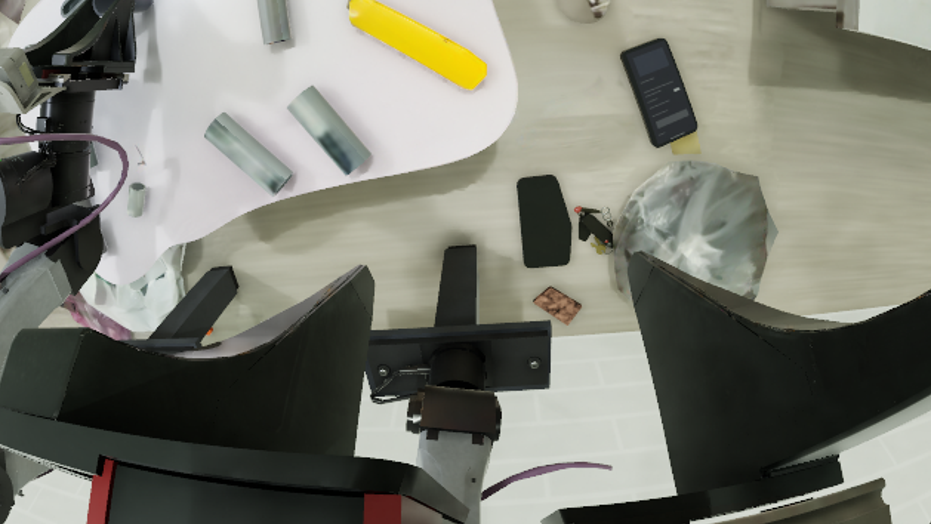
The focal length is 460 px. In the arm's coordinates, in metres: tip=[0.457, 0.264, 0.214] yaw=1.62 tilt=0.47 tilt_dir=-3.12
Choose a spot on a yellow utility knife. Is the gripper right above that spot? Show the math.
Yellow utility knife: at (398, 28)
Going straight down, the gripper lands at: (486, 106)
Error right in the image: about -0.071 m
Error up in the image: about 0.080 m
Image right, in the arm's axes = (cos(yaw), sin(yaw)) = (cos(1.62), sin(1.62)) = (-0.049, 0.999)
Image up, in the arm's axes = (-sin(yaw), cos(yaw)) = (-0.999, -0.049)
Move = error right * image right + error up * image up = -0.071 * (-0.049, 0.999) + 0.080 * (-0.999, -0.049) = (-0.076, -0.075) m
New position = tip + move = (0.457, 0.264) + (-0.076, -0.075) = (0.381, 0.189) m
Length of the move = sqrt((-0.076)^2 + (-0.075)^2) = 0.107 m
Lined up (within 0.02 m)? 0.107 >= 0.02, so no
